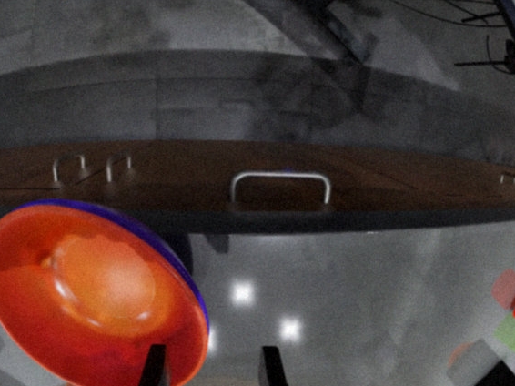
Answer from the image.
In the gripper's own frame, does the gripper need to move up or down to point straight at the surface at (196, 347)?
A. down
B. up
A.
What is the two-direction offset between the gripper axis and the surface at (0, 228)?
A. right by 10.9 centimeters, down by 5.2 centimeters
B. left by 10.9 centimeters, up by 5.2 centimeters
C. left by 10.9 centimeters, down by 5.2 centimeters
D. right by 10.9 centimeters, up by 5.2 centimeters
B.
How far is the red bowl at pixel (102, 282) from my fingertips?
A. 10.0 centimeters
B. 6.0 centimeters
A.
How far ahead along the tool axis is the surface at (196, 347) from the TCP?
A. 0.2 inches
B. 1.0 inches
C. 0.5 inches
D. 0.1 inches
B.
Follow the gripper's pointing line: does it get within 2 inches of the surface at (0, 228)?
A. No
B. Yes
A.
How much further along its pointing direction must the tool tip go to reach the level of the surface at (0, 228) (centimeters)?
1.5 centimeters
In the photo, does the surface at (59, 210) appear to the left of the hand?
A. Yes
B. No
A.
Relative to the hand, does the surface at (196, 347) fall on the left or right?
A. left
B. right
A.
